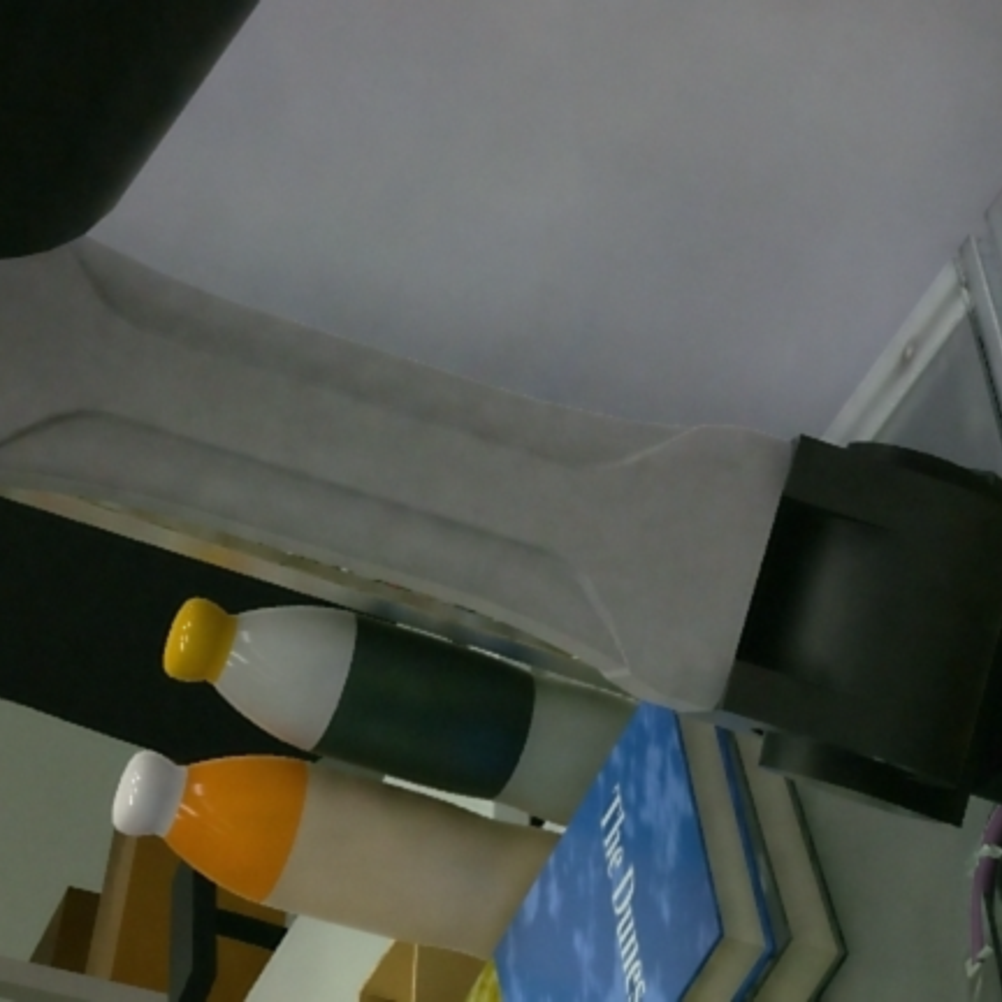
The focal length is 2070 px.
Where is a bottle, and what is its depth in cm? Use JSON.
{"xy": [267, 833], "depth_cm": 83.3}
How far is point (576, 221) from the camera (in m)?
0.79
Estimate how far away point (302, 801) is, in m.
0.84
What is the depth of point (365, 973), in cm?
135.1
